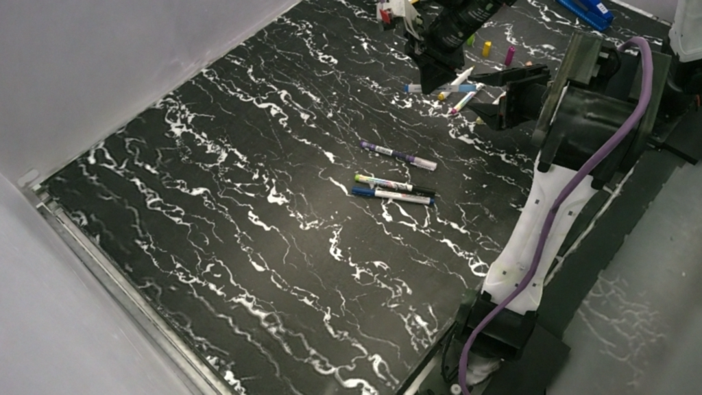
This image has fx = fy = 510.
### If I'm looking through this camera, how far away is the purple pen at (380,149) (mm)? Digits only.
919

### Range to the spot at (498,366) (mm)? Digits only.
699

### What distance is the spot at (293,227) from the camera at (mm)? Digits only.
850

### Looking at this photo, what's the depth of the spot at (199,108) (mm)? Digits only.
1004

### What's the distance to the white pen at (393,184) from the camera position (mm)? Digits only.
876

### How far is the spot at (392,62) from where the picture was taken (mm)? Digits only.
1051

